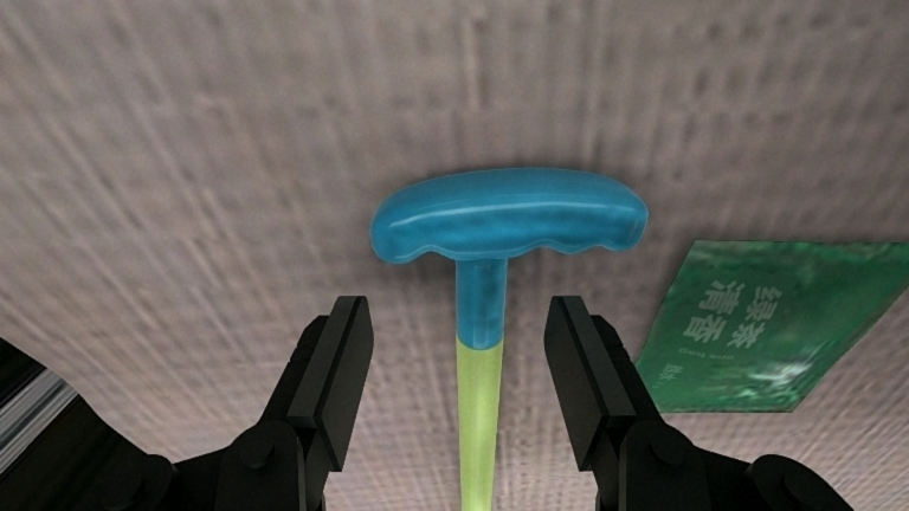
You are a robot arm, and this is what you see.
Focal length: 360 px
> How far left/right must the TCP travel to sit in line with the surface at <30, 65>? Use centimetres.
10.7 centimetres left
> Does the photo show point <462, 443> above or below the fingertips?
Below
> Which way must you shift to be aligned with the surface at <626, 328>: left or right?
Right
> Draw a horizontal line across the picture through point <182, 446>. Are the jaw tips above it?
Yes
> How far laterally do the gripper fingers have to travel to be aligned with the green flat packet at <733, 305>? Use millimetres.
102 millimetres right
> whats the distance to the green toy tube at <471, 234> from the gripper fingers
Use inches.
1.0 inches
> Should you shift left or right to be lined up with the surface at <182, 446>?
Left
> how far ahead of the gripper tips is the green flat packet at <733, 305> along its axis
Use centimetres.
2.6 centimetres
